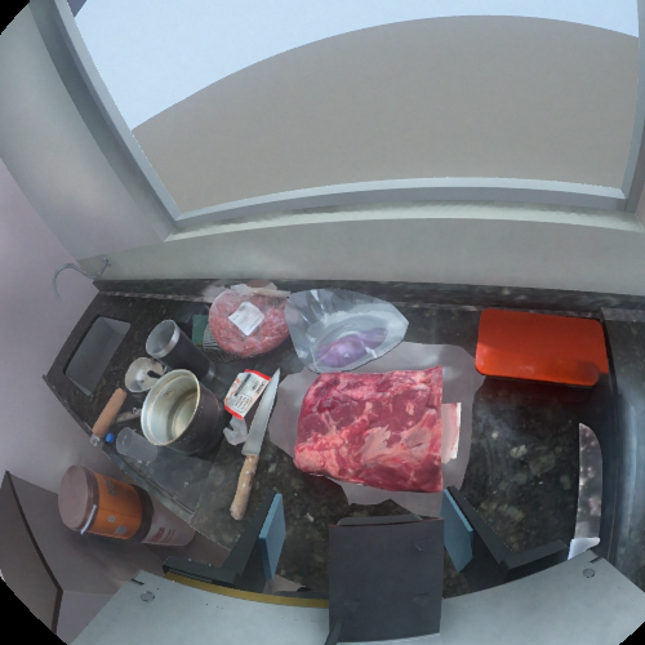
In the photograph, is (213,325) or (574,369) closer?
(574,369)

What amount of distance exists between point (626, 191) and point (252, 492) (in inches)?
35.90

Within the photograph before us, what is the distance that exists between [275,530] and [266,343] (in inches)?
22.41

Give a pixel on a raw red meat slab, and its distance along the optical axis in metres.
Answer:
(346,431), 0.461 metres

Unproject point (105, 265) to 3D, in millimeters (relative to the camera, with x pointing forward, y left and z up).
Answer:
(1093, 980, 239)

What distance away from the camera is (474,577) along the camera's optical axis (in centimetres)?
8.3

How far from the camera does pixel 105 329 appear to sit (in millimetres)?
1314

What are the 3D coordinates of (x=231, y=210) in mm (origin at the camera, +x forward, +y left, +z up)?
(711, 236, 282)

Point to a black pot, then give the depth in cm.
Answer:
(181,397), 67.2 cm

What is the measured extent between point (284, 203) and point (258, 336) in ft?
1.004

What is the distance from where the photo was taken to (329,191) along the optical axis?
58.8 centimetres

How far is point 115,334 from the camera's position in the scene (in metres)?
1.354

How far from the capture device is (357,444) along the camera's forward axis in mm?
450

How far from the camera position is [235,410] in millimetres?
626

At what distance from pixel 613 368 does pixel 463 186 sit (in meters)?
0.459

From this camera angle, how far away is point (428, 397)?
1.420 feet

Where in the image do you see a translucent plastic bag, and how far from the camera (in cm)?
(341, 346), 55.9 cm

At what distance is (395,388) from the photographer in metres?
0.458

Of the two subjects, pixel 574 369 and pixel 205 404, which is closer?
pixel 574 369

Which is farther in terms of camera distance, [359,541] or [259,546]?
[259,546]
